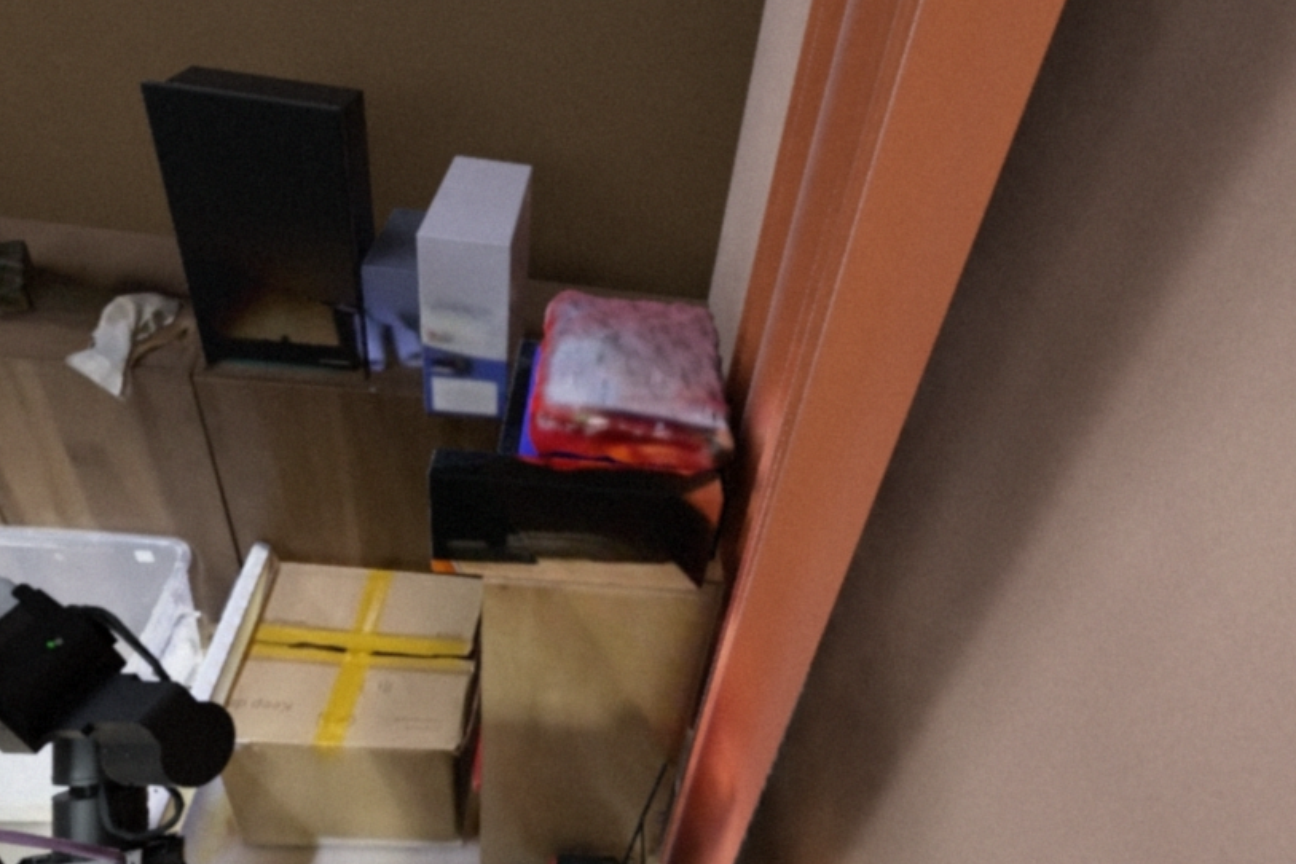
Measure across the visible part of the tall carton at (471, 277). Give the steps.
Physical size ~ 42.7 cm
Opposite edges: (466, 420), (477, 159)
Apparent size = sqrt((477 - 466)**2 + (420 - 159)**2) = 261 px
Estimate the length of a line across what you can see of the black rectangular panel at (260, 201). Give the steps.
Physical size ~ 42.9 cm
Opposite edges: (250, 73), (274, 373)
Apparent size = sqrt((274 - 250)**2 + (373 - 73)**2) = 301 px
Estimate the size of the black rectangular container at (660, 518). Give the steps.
Physical size ~ 31.5 cm
Opposite edges: (428, 508), (715, 530)
Apparent size = sqrt((715 - 428)**2 + (530 - 508)**2) = 288 px
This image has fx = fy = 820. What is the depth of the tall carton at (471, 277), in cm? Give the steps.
Distance from the camera = focal length * physical size / apparent size = 820 * 42.7 / 261 = 134.2 cm
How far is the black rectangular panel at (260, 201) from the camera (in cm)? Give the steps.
Distance from the camera = focal length * physical size / apparent size = 820 * 42.9 / 301 = 116.9 cm
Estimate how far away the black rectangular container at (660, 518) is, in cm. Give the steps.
Distance from the camera = focal length * physical size / apparent size = 820 * 31.5 / 288 = 89.7 cm
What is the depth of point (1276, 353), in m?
0.31
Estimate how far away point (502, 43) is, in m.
1.43
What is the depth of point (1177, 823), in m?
0.34
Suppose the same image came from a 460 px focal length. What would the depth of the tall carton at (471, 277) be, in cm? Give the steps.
Distance from the camera = focal length * physical size / apparent size = 460 * 42.7 / 261 = 75.3 cm
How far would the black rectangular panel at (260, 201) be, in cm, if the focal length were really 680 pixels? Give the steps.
Distance from the camera = focal length * physical size / apparent size = 680 * 42.9 / 301 = 96.9 cm
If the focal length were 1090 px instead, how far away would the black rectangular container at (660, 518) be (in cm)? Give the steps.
Distance from the camera = focal length * physical size / apparent size = 1090 * 31.5 / 288 = 119.2 cm
